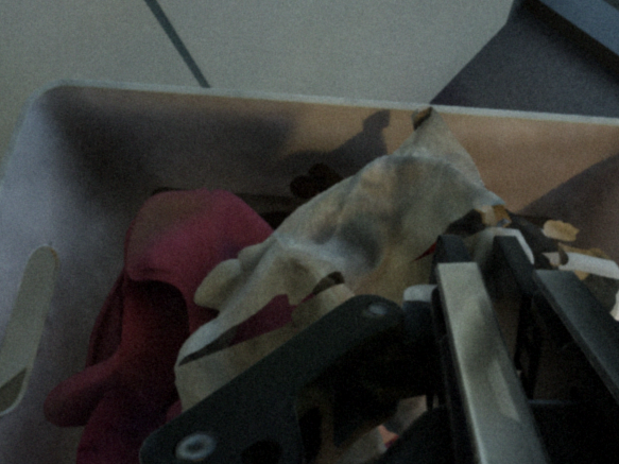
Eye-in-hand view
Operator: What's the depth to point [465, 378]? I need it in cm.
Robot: 8.0 centimeters.
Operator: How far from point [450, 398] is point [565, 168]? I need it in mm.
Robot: 315 millimeters.
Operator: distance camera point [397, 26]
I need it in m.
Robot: 1.096 meters.
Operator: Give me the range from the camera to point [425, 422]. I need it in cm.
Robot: 8.6 centimeters.
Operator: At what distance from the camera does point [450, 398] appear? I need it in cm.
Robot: 8.1 centimeters.
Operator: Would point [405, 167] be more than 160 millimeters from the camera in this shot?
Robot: Yes.
